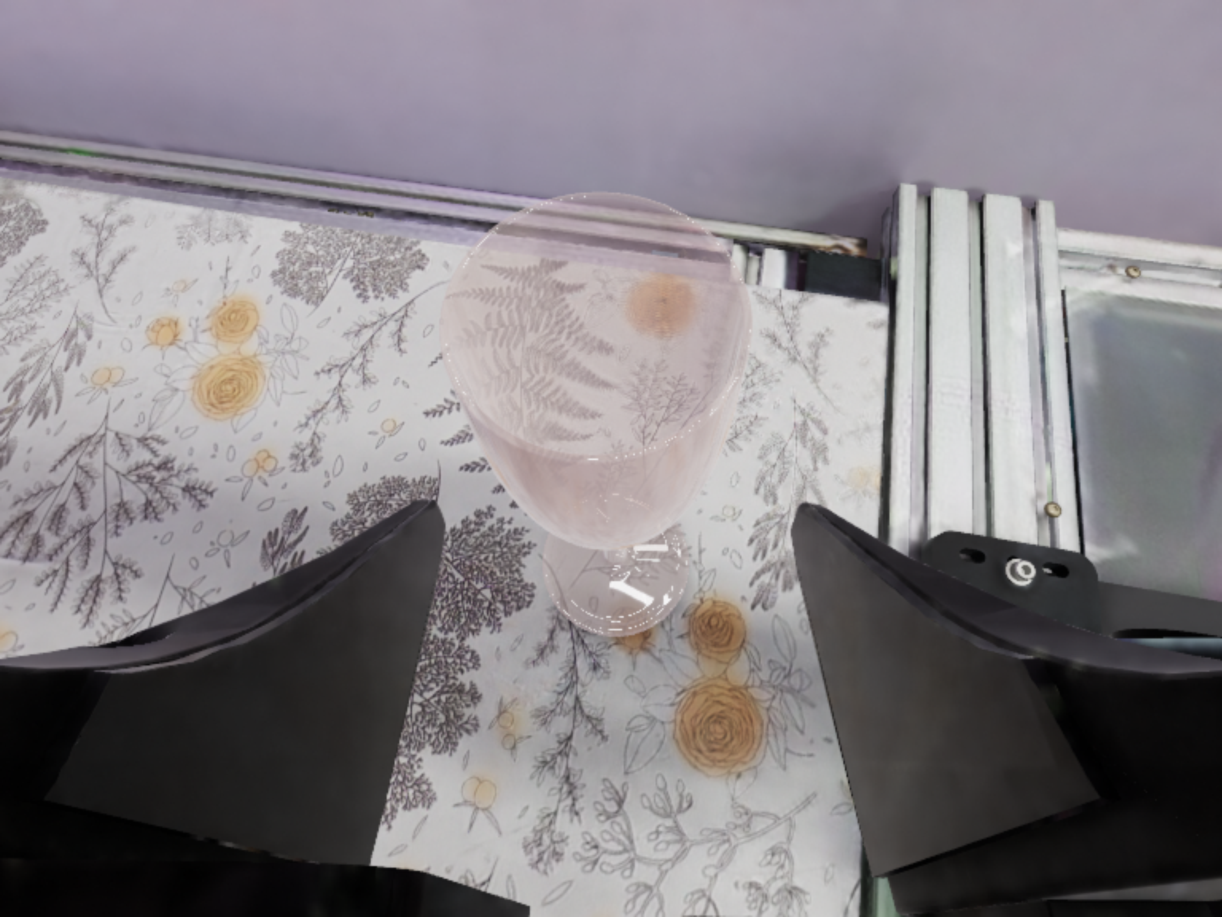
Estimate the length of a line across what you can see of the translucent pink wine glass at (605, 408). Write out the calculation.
Physical size ≈ 5.0 cm
Edge pixels: (489, 464), (750, 340)
Size in the image = √((750 - 489)² + (464 - 340)²) = 289 px
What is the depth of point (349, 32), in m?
0.35
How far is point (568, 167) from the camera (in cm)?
41.8
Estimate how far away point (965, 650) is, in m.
0.08
